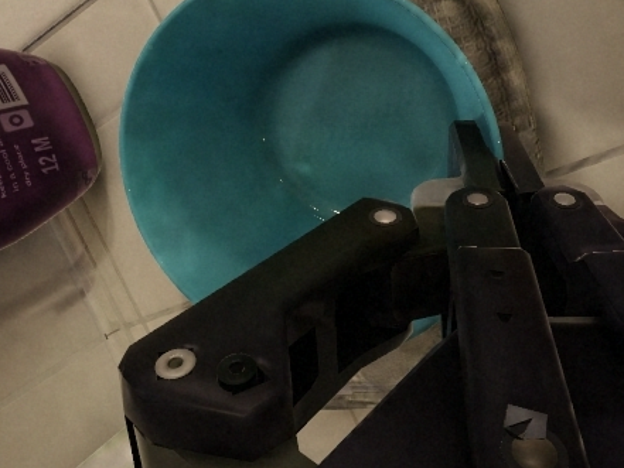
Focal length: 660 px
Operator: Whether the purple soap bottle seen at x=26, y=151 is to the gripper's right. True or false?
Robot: False
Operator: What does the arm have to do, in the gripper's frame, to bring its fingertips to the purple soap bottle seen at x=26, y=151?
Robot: 19.3 cm to the left, 6.8 cm down and 13.8 cm forward
